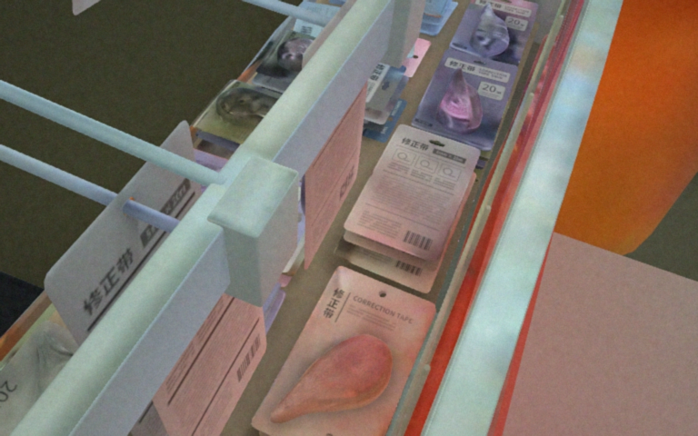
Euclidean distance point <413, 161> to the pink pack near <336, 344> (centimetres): 20.1
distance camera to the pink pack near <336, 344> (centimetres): 49.9
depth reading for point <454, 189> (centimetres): 58.7
